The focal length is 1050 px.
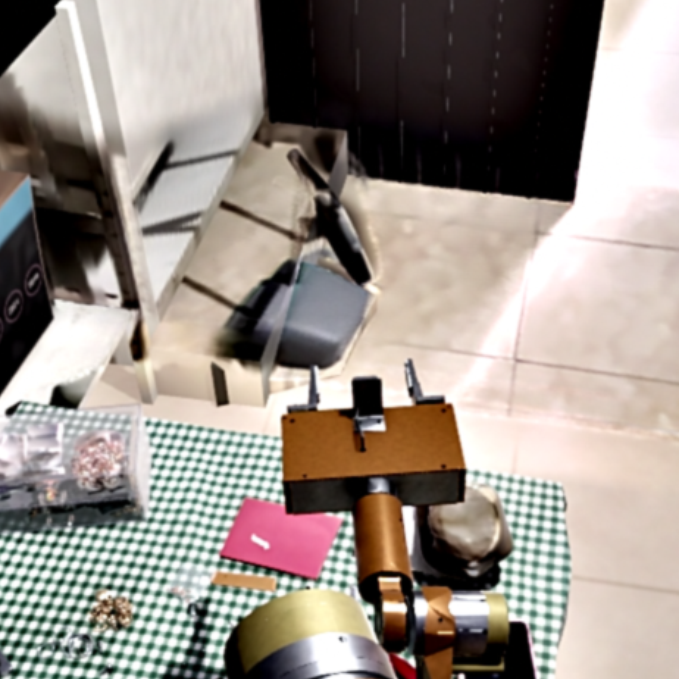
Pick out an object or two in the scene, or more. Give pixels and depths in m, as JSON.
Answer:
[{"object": "pink notebook", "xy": [285, 544], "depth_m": 1.242}, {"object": "orange strip", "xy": [252, 579], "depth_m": 1.212}, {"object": "small clear plastic bag", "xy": [197, 578], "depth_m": 1.212}, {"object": "brown stone", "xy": [443, 540], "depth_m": 1.155}]

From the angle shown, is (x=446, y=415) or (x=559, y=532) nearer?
(x=446, y=415)

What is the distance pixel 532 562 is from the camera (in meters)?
1.220

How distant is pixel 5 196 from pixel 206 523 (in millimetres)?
928

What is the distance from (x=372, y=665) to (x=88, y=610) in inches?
31.21

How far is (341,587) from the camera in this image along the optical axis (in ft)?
3.948

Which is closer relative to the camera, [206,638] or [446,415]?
[446,415]

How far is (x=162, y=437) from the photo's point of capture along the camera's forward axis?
1384 millimetres

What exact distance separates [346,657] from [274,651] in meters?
0.033

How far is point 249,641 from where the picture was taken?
1.603 feet

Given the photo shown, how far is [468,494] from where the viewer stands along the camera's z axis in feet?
3.883

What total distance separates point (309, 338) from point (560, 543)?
134.1 centimetres

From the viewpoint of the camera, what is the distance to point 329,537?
1.248 metres

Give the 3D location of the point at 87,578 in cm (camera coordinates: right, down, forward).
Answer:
(-29.1, 27.6, 122.4)

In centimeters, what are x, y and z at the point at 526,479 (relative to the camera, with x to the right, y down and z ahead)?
(23.5, 17.6, 131.1)

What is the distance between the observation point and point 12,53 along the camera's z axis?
65.13 inches

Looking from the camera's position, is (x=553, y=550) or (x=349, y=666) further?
(x=553, y=550)

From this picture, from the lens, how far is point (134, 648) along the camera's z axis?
115.3 cm
